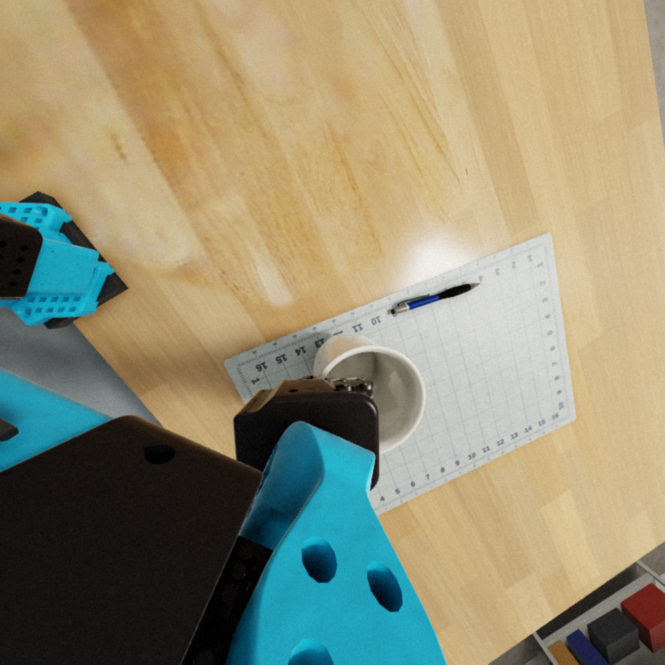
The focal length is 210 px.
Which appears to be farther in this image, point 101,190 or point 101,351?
point 101,351

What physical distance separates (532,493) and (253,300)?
0.55m

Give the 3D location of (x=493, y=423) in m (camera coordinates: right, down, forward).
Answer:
(0.246, 0.139, 0.323)

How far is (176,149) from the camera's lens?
0.21m

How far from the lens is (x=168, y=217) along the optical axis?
0.22 metres

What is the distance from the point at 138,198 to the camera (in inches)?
8.40

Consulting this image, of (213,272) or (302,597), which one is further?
(213,272)

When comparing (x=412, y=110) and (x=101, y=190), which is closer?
(x=101, y=190)

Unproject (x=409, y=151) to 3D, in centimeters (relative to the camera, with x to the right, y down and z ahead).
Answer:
(8.9, -20.8, 24.4)

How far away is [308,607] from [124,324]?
1.004 ft

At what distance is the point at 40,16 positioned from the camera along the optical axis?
18.2cm

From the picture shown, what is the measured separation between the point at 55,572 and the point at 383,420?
17.8cm

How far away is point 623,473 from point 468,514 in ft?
1.04

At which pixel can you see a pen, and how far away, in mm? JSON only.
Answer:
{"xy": [409, 306], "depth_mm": 262}

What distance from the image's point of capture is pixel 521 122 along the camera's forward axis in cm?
25.8

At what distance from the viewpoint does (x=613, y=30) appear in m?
0.26

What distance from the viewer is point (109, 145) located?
0.667 ft

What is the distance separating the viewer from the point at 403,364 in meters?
0.15
